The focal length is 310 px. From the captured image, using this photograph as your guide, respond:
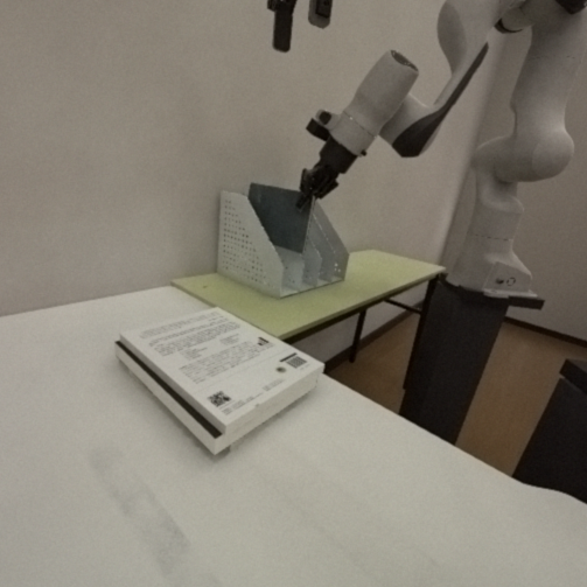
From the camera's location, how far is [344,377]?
1760mm

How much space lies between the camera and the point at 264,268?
0.800 meters

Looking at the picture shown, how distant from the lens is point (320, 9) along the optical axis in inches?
11.85

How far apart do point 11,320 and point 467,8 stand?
41.12 inches

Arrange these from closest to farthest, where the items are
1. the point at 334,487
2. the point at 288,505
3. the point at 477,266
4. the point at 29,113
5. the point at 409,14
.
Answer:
the point at 288,505, the point at 334,487, the point at 29,113, the point at 477,266, the point at 409,14

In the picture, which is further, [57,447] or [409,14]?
[409,14]

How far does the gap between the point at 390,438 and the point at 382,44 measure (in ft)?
4.814

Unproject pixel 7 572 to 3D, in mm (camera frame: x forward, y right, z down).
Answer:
(233, -215, 210)

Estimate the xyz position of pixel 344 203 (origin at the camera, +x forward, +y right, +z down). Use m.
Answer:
(1.394, 0.230, -0.402)

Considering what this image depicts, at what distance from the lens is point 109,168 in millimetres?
647

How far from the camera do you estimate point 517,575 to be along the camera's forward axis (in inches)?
10.74

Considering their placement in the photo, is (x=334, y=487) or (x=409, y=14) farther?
(x=409, y=14)

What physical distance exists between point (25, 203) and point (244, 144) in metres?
0.540

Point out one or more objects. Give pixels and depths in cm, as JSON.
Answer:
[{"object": "desk file rack", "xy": [322, 247], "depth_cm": 97.4}, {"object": "white book", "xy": [245, 375], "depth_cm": 41.0}]

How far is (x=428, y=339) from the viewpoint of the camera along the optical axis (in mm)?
960

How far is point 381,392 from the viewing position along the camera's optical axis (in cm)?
166.8

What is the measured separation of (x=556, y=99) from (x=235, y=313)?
2.748 feet

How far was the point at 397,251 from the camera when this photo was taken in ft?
6.861
